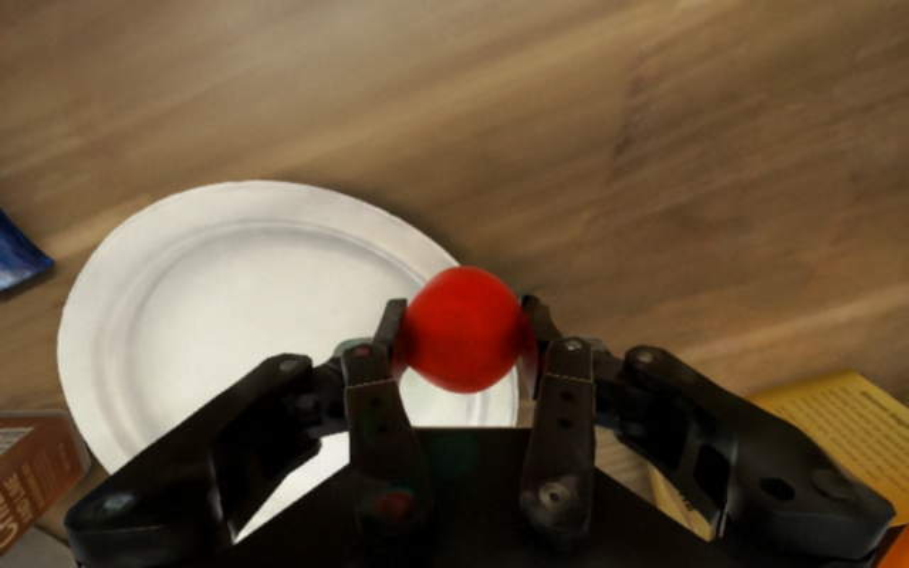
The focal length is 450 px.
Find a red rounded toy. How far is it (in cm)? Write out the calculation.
Position in the image: (462, 323)
Edge pixels: (436, 386), (492, 274)
Span in pixels = sqrt((492 - 436)**2 + (386 - 274)**2) = 125 px
Real span ~ 4.2 cm
Depth = focal length * real span / span in pixels = 450 * 4.2 / 125 = 15.1 cm
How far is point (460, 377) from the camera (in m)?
0.144
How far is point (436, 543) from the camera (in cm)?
7.0
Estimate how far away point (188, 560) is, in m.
0.075
